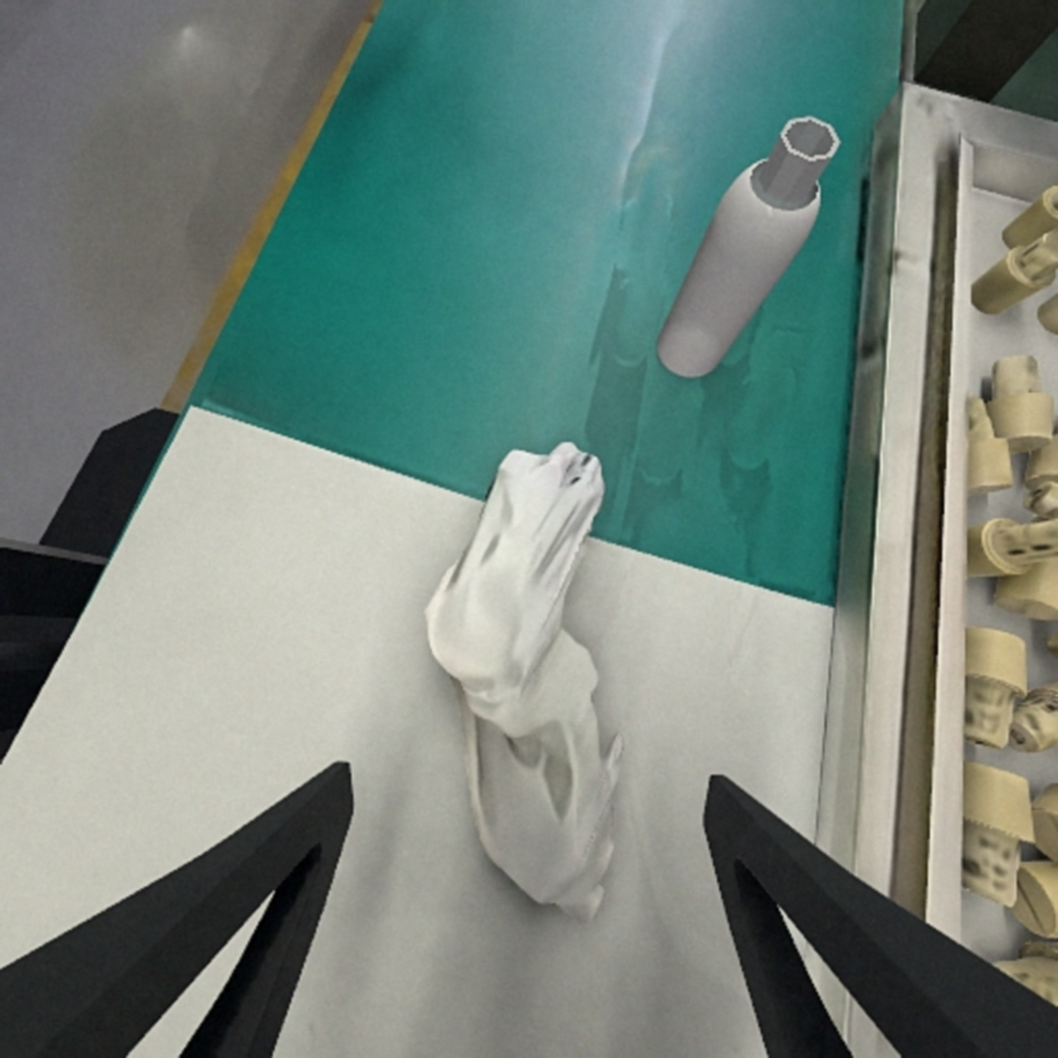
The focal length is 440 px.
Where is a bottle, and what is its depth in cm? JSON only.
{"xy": [747, 271], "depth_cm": 14.5}
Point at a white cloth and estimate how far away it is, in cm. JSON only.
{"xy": [567, 829], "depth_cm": 14.0}
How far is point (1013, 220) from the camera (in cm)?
22.8
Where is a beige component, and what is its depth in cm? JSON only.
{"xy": [980, 470], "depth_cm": 17.5}
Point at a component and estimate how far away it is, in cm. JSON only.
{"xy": [990, 672], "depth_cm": 15.4}
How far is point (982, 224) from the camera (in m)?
0.226
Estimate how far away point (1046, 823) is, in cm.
14.8
